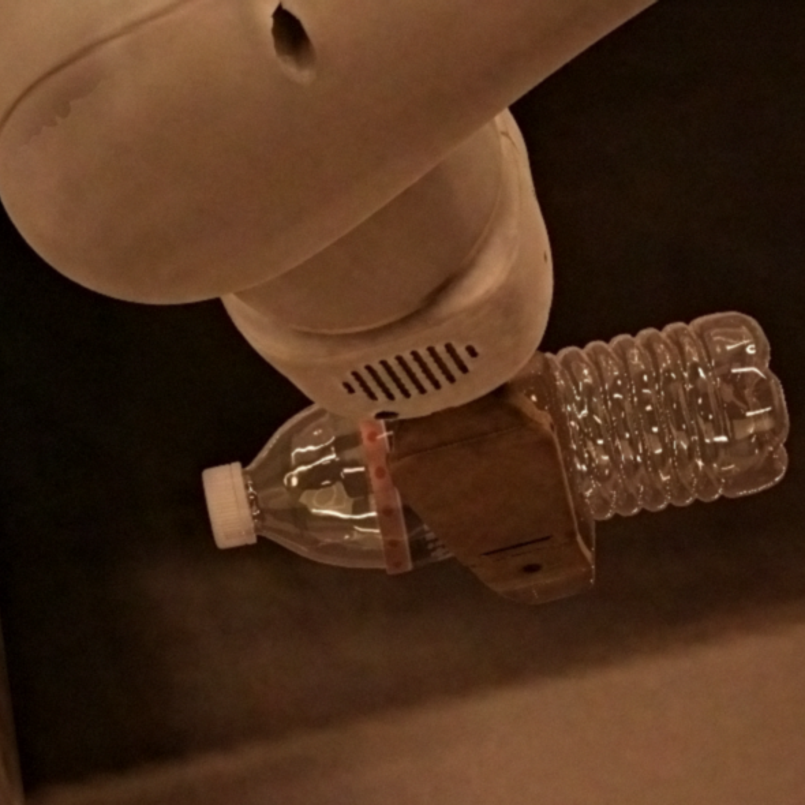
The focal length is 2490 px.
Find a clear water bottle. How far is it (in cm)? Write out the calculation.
Pixel: (658, 416)
Edges: (653, 327), (694, 500)
Span in pixels = √((694 − 653)² + (500 − 327)²) = 178 px
Actual span ≈ 6.1 cm
Distance = focal length × actual span / span in pixels = 2490 × 6.1 / 178 = 85.3 cm
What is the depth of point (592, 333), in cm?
92.9
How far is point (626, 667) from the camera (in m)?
0.846
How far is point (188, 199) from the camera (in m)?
0.471
